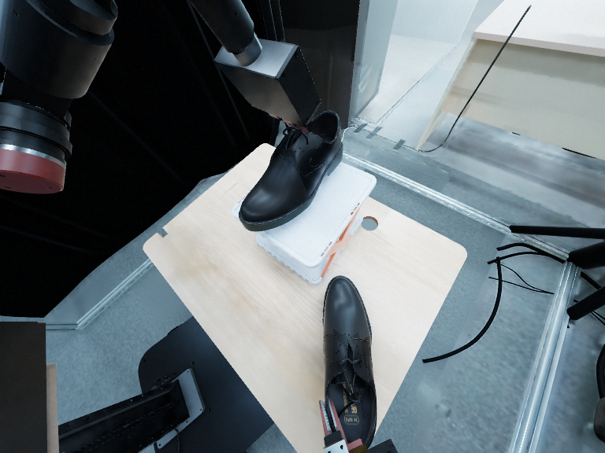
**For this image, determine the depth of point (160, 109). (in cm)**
118.9

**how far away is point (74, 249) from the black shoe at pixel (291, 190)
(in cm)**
179.9

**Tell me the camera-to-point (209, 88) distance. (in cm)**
126.2

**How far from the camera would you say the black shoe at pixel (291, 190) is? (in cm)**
33.4

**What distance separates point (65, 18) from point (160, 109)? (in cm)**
138.1

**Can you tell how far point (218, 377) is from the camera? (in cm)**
79.0

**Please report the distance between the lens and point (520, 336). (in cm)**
96.4

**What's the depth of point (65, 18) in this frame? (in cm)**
15.2

